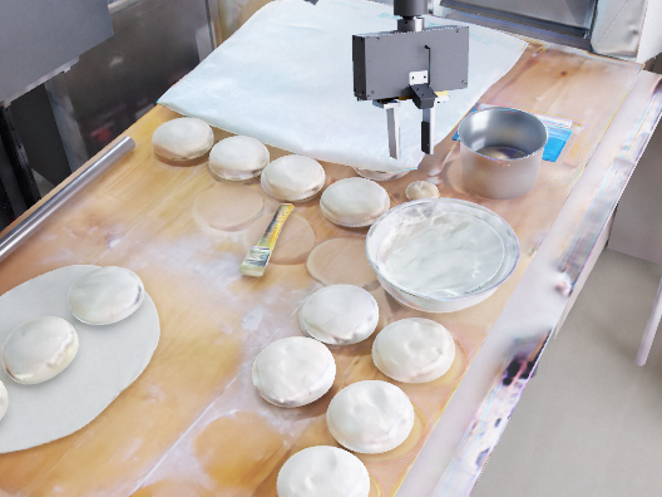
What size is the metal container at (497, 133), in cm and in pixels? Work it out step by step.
Actual size ≈ 12.0 cm
Edges: (460, 153), (542, 153)
Size in the image = 542 - 460 = 82 px
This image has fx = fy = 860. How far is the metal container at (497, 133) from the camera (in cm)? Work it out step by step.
Depth = focal length * actual size / size in the image = 860 * 12.0 / 82 = 125.9 cm
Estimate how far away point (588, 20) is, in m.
1.58
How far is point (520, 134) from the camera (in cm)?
134.7
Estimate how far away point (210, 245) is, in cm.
127.9
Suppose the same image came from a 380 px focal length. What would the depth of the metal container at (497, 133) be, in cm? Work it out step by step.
Depth = focal length * actual size / size in the image = 380 * 12.0 / 82 = 55.6 cm
